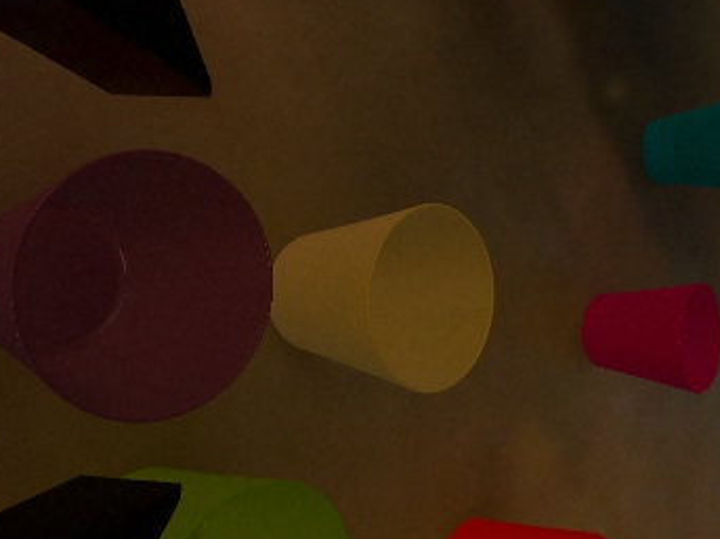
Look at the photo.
Question: I'd like to know the distance between the pale yellow plastic cup located at (431, 298) and the teal plastic cup located at (700, 160). No need to be exact. Reply in plain English.
Answer: The estimated distance from the teal plastic cup located at (700, 160) to the pale yellow plastic cup located at (431, 298) is 34 cm.

Question: The pale yellow plastic cup located at (431, 298) is how far from the camera? No need to be exact. Reply in plain English.
Answer: From where the picture was taken, the pale yellow plastic cup located at (431, 298) is about 35 cm away.

Question: Is the purple plastic cup located at (133, 246) more remote from the camera than the pink plastic cup located at (687, 342)?
Answer: no

